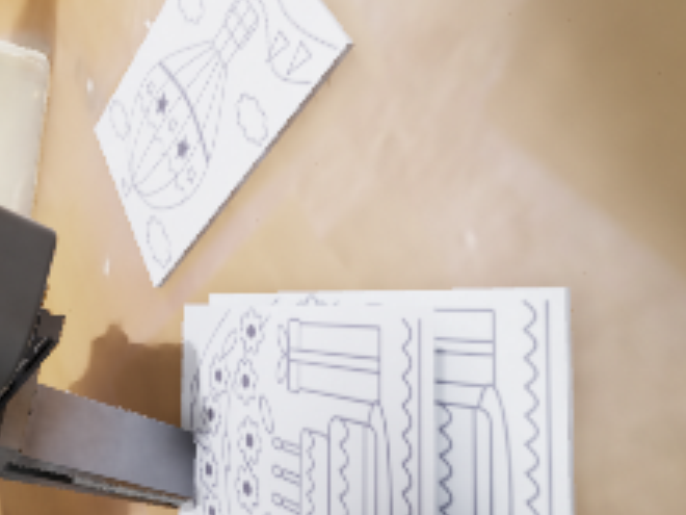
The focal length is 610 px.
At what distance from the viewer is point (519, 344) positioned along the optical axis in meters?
0.140

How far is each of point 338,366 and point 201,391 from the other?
0.077 m

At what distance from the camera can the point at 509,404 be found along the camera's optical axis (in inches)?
5.53

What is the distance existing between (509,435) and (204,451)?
0.109 m

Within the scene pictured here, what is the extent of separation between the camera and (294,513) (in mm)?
162

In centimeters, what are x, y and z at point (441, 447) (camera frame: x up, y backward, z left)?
(-4.7, -15.0, -2.3)

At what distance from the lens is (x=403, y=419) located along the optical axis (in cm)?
13.4

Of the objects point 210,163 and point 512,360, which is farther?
point 210,163

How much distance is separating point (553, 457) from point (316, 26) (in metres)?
0.136

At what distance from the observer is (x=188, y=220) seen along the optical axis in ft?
0.729

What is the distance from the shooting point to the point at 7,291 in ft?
0.387

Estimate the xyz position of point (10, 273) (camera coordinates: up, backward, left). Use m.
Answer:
(-0.003, -0.121, 0.070)

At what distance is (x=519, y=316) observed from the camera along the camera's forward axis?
0.461 ft

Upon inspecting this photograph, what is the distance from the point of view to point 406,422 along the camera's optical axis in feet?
0.436

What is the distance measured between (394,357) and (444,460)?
3.3cm

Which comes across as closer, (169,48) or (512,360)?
(512,360)
